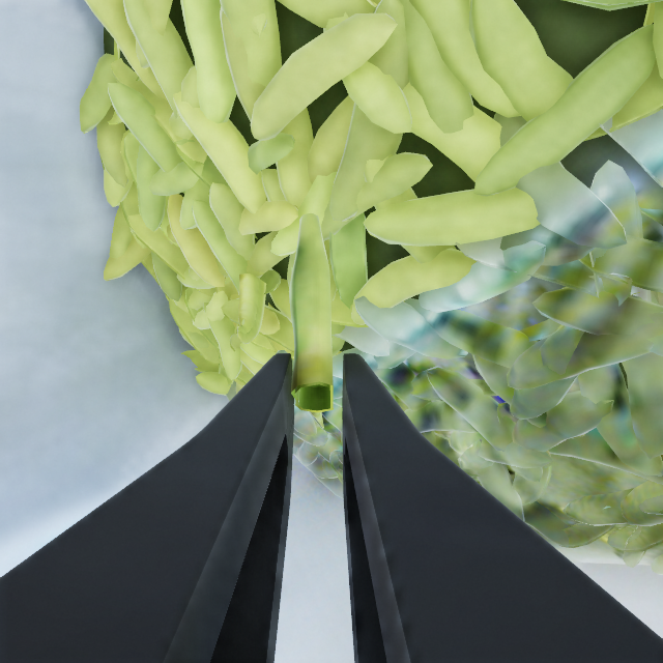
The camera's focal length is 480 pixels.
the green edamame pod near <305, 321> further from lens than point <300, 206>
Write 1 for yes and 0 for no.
0
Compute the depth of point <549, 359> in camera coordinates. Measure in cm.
About 12.3 centimetres
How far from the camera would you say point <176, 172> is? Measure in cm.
About 17.1 centimetres
